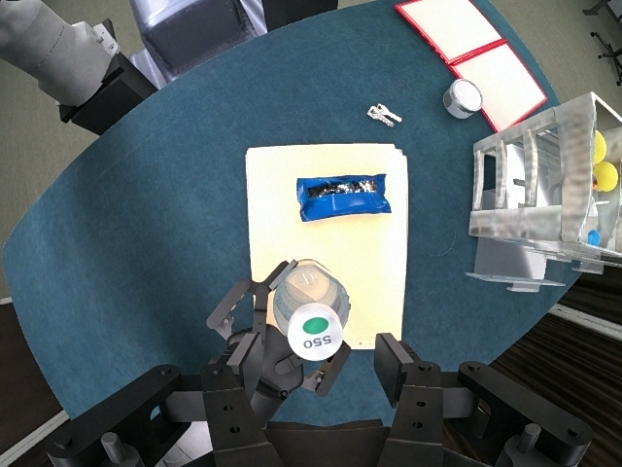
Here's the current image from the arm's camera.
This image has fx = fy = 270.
Q: What's the distance to the yellow ball near (608, 178) from the camera position?
A: 16.0 cm.
Q: From this vantage point, how far off is the blue packet near (319, 203)?
A: 35.3 cm.
Q: Is the spot at pixel (133, 251) at less than 20 cm from the camera?
A: No.
Q: Compared with the spot at pixel (523, 211), is the small silver keys near (383, 111) closer to the camera?
A: No.
